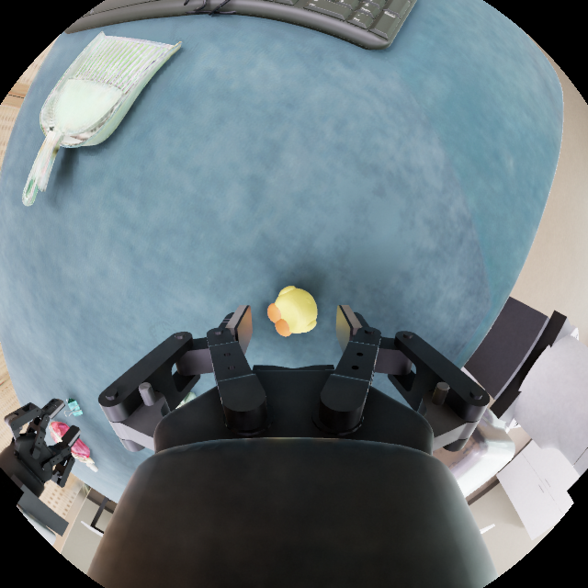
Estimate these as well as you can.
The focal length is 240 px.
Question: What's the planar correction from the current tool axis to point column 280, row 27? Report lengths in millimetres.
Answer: Left 11 mm / up 244 mm

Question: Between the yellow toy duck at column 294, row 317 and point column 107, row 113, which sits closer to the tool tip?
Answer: The yellow toy duck at column 294, row 317

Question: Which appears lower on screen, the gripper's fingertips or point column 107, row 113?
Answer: The gripper's fingertips

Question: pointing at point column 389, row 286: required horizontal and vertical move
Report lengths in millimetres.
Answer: Right 76 mm / up 14 mm

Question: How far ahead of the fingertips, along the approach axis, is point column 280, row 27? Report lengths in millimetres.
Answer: 32 mm

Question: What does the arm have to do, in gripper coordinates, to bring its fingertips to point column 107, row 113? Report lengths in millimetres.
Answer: Left 160 mm / up 174 mm / forward 17 mm

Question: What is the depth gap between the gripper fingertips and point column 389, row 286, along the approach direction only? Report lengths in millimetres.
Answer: 34 mm

